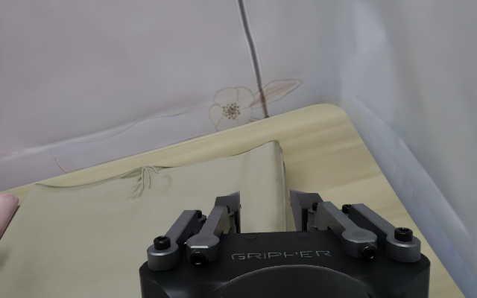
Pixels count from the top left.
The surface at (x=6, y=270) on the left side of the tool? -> yes
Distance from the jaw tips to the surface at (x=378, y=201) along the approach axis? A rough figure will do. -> roughly 0.06 m
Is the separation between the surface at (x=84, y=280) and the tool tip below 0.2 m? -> yes
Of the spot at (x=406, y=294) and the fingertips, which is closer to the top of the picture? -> the fingertips
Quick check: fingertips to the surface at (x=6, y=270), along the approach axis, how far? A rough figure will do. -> roughly 0.04 m
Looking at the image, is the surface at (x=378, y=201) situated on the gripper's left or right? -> right
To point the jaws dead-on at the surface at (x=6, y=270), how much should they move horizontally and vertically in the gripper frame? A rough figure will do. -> left: 0.21 m, down: 0.08 m
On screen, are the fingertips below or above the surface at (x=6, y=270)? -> above
